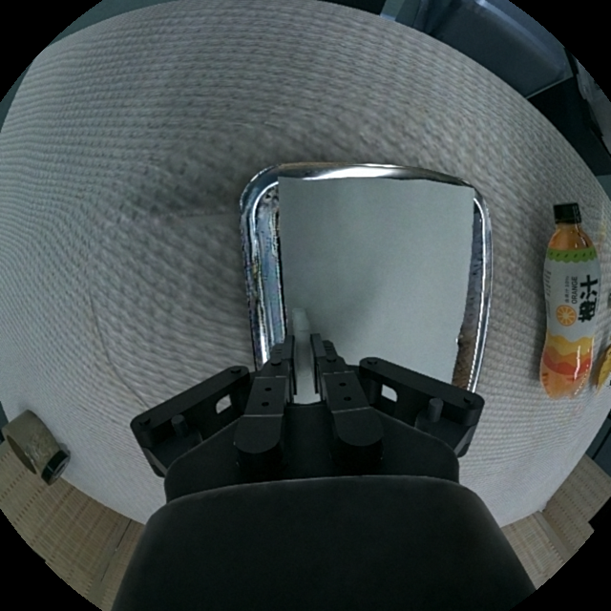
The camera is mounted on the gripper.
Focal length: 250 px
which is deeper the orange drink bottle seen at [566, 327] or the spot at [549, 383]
The spot at [549, 383]
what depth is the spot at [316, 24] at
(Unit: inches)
About 4.8 inches
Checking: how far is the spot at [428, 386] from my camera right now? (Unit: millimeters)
About 85 millimeters
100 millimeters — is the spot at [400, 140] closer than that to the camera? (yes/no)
No
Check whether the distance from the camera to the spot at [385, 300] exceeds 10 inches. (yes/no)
No
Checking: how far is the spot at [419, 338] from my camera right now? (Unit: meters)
About 0.183 meters
